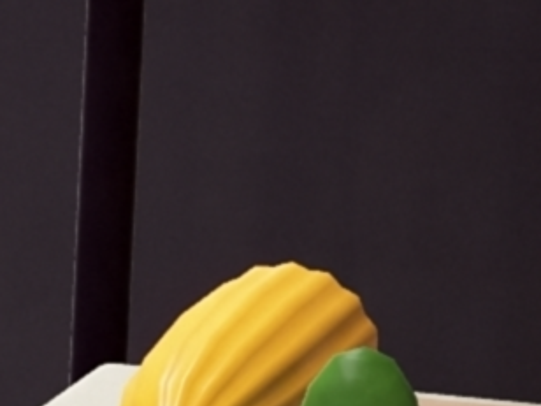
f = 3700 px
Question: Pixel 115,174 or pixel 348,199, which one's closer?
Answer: pixel 115,174

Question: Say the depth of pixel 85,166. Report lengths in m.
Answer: 1.16

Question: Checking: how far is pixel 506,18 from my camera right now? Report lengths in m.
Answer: 1.34

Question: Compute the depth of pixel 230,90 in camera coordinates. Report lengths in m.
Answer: 1.36

